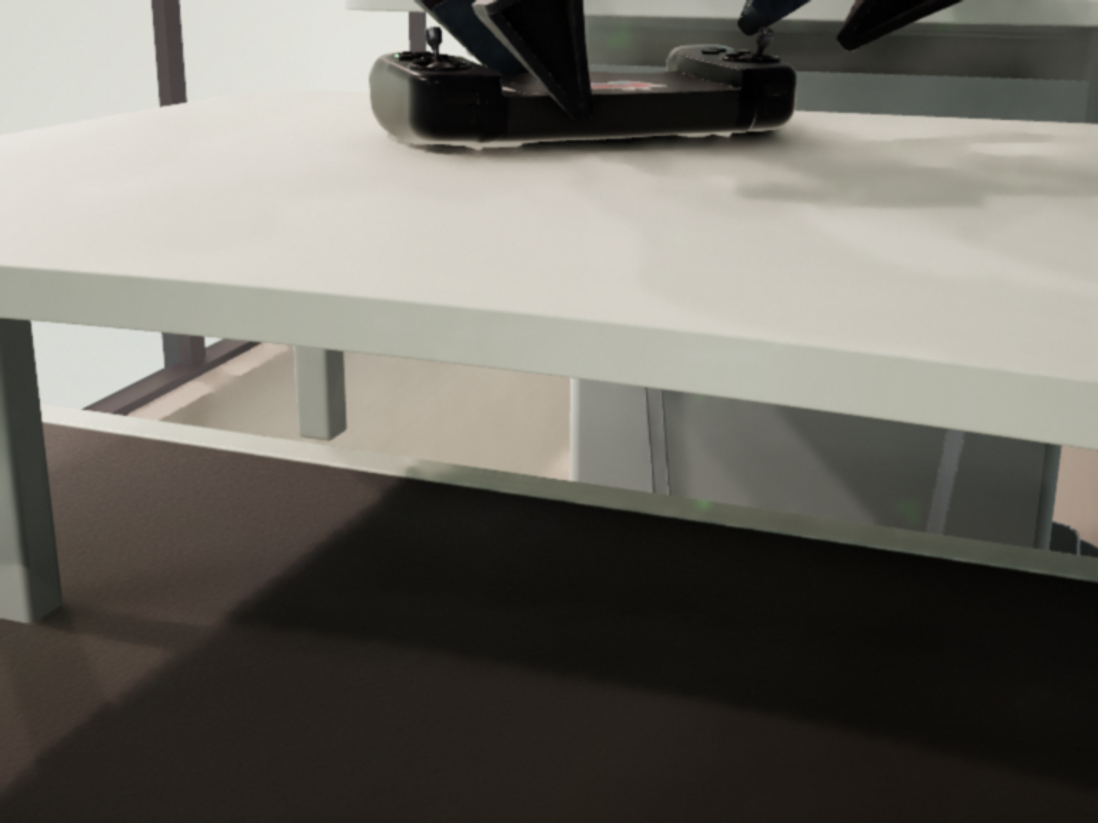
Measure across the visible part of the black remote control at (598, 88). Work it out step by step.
Real span ≈ 22.2 cm
Edges: (369, 87), (796, 89)
Span in pixels = √((796 - 369)² + (89 - 87)²) = 427 px
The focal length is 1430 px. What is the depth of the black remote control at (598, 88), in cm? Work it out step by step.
Depth = focal length · real span / span in pixels = 1430 · 22.2 / 427 = 74.3 cm
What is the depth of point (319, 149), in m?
0.717
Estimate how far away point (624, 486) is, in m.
1.257
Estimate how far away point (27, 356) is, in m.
0.650
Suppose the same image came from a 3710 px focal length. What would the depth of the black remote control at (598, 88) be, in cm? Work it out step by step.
Depth = focal length · real span / span in pixels = 3710 · 22.2 / 427 = 192.9 cm
